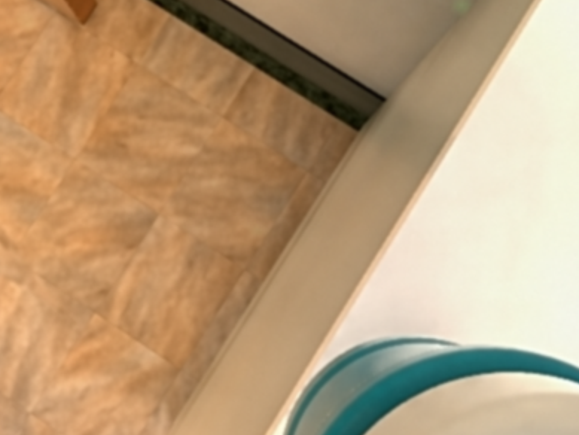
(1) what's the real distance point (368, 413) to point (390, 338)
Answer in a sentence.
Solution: The Euclidean distance from point (368, 413) to point (390, 338) measures 58mm.
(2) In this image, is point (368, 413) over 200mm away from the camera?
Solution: No
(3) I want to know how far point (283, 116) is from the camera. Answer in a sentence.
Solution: Point (283, 116) sits 1079mm from the camera.
